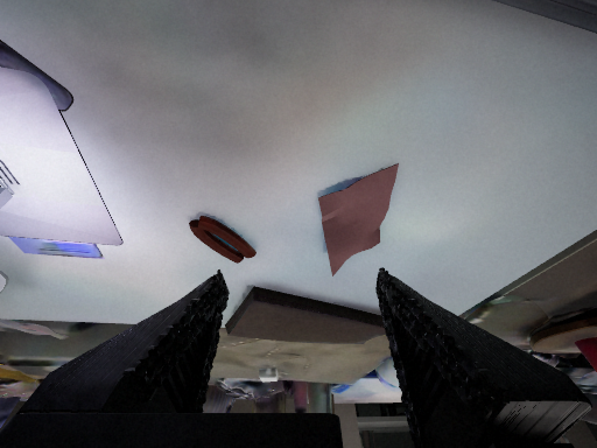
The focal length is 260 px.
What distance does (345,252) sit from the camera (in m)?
0.279

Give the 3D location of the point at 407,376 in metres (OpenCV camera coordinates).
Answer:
(0.044, 0.061, 0.103)

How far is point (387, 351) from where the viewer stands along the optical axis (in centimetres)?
63.8

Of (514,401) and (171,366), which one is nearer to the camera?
(514,401)

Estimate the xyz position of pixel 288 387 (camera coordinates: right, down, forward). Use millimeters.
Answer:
(-34, 563, 885)

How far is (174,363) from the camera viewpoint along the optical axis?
81mm

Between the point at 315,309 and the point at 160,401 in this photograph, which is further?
the point at 315,309

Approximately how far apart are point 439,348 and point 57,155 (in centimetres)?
27.8

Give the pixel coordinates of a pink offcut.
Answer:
[360, 200]

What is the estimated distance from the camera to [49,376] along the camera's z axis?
6.1 cm

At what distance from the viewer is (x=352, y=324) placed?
1.415 ft

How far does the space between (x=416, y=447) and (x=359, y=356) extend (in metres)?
0.623

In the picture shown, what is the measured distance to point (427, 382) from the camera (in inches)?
3.71

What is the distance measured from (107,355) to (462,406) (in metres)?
0.097

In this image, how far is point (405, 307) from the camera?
10.3 cm

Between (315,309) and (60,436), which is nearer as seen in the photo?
(60,436)

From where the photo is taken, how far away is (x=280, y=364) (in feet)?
2.239
